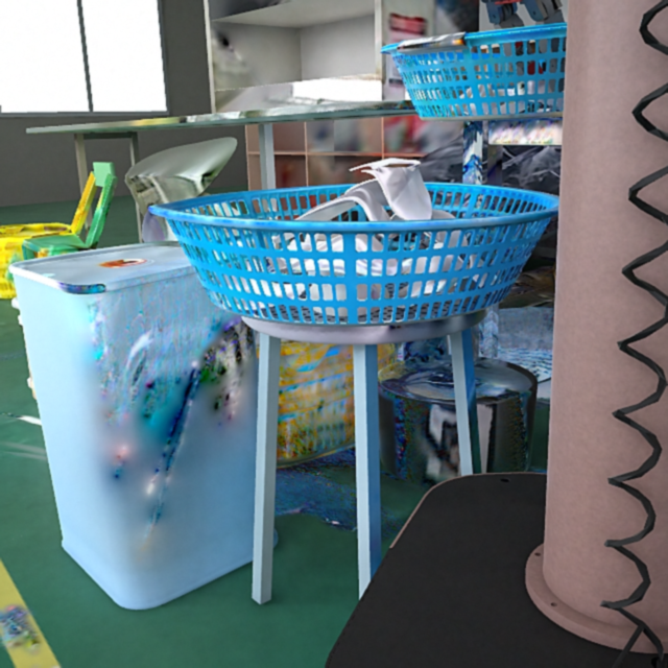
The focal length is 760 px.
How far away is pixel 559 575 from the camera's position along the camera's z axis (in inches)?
28.42

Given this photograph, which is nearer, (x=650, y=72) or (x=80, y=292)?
(x=650, y=72)

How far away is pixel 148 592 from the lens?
1.170 metres

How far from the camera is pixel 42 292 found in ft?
3.680

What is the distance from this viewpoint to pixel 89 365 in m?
1.067

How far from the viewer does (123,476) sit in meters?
1.112

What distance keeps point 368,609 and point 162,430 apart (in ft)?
1.653

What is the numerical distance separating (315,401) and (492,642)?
0.942 m

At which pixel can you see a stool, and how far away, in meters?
(262, 581), 1.153 meters

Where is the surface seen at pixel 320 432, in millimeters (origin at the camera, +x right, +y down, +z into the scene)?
(-28, 215, 1649)

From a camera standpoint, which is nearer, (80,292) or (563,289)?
(563,289)

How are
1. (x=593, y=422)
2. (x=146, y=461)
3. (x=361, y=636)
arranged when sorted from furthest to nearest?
(x=146, y=461)
(x=361, y=636)
(x=593, y=422)

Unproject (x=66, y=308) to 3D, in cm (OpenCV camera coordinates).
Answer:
(-37.8, -3.6, 106.7)

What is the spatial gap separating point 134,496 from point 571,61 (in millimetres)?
843

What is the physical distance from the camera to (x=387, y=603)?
74.8 centimetres

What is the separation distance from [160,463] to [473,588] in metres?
0.552

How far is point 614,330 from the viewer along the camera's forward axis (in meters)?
0.625

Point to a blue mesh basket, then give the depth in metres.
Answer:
(433,45), 1.144 metres

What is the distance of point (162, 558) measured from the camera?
117.1 centimetres
